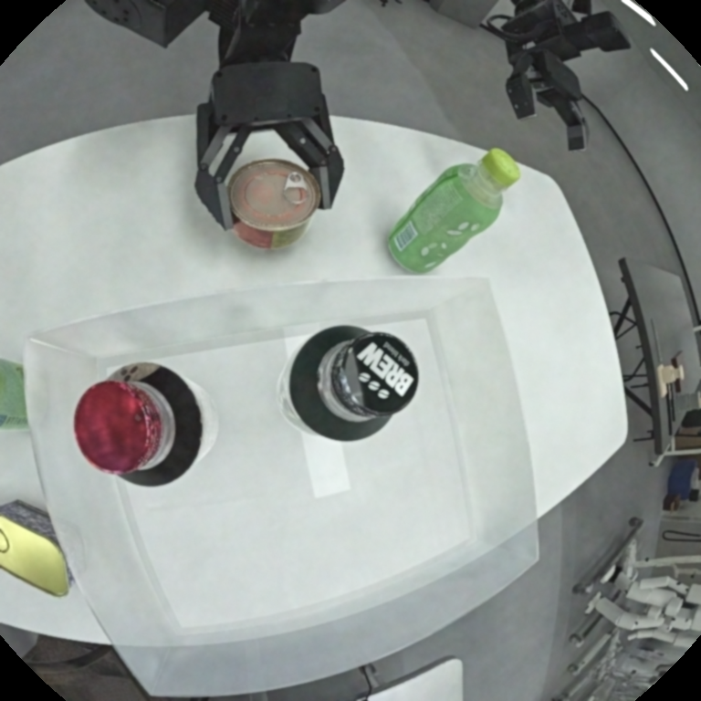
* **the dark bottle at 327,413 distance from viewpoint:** 0.152 metres
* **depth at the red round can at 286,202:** 0.221 metres
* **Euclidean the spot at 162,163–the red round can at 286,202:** 0.174 metres
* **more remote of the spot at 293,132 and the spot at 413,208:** The spot at 413,208
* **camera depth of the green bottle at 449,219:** 0.224 metres
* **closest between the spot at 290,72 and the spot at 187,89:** The spot at 290,72
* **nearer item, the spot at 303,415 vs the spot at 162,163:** The spot at 303,415
